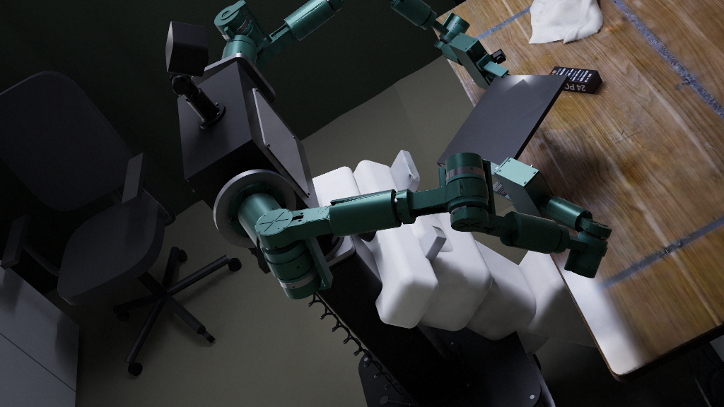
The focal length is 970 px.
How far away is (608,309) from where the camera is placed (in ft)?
6.43

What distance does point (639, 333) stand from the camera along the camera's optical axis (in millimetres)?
1885

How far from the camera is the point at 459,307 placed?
2495 mm

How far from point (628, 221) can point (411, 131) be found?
2153mm

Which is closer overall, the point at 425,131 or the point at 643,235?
the point at 643,235

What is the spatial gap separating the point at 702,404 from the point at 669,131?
34.31 inches

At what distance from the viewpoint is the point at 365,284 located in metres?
2.33

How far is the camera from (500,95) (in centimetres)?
224.9

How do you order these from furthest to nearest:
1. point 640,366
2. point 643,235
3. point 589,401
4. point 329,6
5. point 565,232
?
point 589,401
point 329,6
point 643,235
point 640,366
point 565,232

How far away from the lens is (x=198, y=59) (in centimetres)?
190.5

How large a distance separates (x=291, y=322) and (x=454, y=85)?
1.27 m

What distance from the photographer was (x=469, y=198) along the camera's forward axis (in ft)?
5.23

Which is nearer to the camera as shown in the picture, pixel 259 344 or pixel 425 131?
pixel 259 344

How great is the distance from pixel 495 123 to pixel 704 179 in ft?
1.52

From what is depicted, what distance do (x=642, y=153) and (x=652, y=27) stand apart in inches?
17.16

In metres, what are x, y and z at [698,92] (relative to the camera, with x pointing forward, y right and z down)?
(2.226, 0.770, -0.255)

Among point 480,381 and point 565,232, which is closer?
point 565,232

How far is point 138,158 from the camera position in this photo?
147.27 inches

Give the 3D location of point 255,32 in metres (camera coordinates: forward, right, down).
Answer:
(2.404, -0.263, -0.423)

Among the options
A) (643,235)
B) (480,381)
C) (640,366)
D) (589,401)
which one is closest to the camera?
(640,366)

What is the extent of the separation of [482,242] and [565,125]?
3.901ft

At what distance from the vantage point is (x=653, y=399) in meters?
2.77

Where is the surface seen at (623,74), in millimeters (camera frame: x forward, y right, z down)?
(2394, 644, -317)
